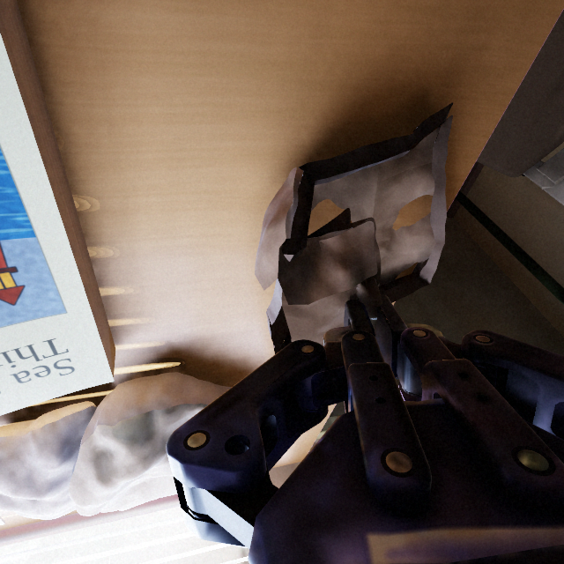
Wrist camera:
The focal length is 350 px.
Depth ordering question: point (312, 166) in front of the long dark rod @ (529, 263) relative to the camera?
Yes.
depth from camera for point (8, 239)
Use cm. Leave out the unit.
12.7
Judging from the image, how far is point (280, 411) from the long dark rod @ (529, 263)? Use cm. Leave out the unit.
74.4
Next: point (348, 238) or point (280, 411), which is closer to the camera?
point (280, 411)
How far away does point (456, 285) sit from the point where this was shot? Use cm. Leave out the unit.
91.0
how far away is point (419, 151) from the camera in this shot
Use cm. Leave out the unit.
17.0
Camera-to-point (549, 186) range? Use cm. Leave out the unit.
52.6
